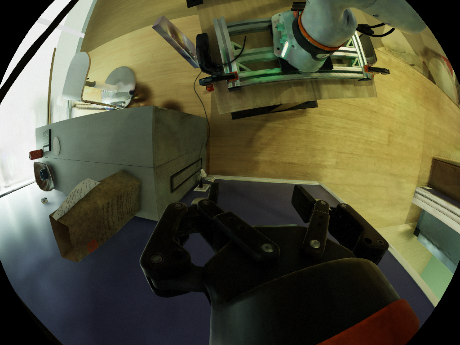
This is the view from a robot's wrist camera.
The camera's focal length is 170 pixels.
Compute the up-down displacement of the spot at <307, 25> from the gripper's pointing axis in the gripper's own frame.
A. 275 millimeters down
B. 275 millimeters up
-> B
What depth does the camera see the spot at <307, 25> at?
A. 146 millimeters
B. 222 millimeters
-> B
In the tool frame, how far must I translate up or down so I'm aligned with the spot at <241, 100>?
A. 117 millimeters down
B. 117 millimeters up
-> B
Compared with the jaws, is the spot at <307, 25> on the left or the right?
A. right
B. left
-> A
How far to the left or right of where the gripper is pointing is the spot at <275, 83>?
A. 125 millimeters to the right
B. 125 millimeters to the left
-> A
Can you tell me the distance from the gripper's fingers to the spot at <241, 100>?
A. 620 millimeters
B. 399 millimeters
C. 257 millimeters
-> B
